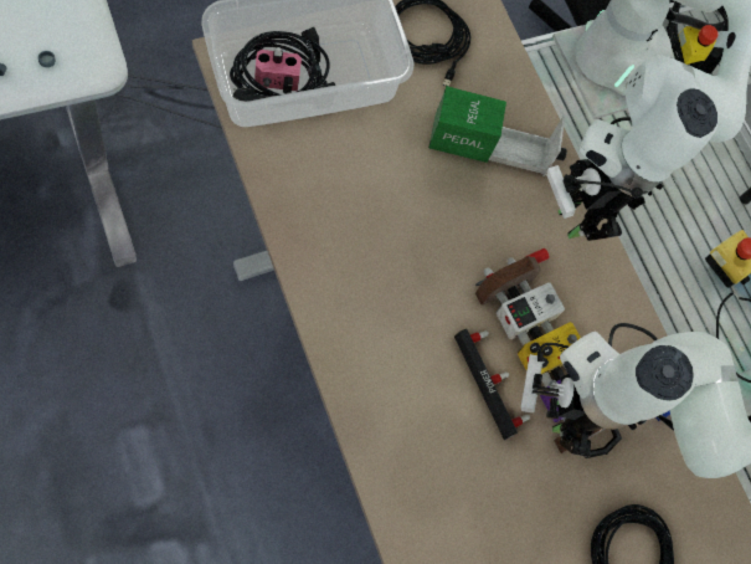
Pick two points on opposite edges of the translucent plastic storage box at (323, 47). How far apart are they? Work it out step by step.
Actual size ≈ 33.5 cm
Opposite edges: (212, 67), (405, 34)
Size in pixels = √((405 − 212)² + (67 − 34)²) = 196 px
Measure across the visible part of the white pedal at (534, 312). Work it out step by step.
Actual size ≈ 10.5 cm
Opposite edges: (504, 328), (560, 300)
Size in pixels = √((560 − 504)² + (328 − 300)²) = 63 px
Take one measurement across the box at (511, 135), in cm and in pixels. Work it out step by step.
Actual size ≈ 25.2 cm
Opposite edges: (434, 116), (565, 149)
Size in pixels = √((565 − 434)² + (149 − 116)²) = 135 px
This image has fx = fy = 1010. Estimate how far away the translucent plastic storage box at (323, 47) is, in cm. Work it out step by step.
Distance = focal length × actual size / size in pixels = 1010 × 33.5 / 196 = 172.6 cm
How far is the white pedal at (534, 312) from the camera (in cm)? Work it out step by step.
Distance = focal length × actual size / size in pixels = 1010 × 10.5 / 63 = 168.3 cm
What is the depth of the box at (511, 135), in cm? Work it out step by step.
Distance = focal length × actual size / size in pixels = 1010 × 25.2 / 135 = 188.5 cm
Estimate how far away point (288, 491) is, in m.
2.336
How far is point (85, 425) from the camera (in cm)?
228.5
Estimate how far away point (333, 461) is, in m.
2.390
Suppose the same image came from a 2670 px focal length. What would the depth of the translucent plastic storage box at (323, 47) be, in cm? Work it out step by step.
Distance = focal length × actual size / size in pixels = 2670 × 33.5 / 196 = 456.4 cm
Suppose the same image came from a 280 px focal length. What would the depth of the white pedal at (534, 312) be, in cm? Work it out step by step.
Distance = focal length × actual size / size in pixels = 280 × 10.5 / 63 = 46.7 cm
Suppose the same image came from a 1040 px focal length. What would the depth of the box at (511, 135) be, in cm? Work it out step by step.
Distance = focal length × actual size / size in pixels = 1040 × 25.2 / 135 = 194.1 cm
